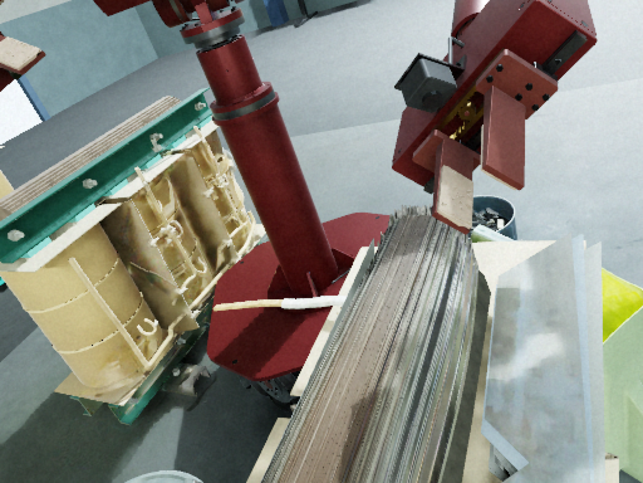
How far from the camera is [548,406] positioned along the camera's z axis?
0.411 meters

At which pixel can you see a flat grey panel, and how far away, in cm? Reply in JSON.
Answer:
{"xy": [523, 362], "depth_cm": 45.4}

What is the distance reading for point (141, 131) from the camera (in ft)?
4.507

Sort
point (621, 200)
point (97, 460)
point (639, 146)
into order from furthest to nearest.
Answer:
point (639, 146), point (621, 200), point (97, 460)

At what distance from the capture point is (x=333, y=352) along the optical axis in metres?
0.419

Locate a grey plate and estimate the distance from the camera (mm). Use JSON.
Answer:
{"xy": [594, 257], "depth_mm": 543}

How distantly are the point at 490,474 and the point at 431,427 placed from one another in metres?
0.078

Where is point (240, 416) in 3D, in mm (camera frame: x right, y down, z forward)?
(-209, 451, 1310)

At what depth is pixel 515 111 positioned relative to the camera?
0.286 meters

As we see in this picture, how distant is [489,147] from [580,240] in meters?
0.377

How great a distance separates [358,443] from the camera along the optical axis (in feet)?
1.114

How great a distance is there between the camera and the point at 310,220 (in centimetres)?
114.8

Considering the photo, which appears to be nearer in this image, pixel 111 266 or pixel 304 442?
pixel 304 442

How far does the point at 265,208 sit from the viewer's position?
3.641 ft

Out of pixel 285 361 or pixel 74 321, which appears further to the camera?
pixel 74 321

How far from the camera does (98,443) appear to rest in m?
1.391

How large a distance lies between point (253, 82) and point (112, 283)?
0.622m

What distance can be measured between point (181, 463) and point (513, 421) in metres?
1.049

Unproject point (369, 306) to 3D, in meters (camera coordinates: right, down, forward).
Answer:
(0.042, 0.057, 0.446)
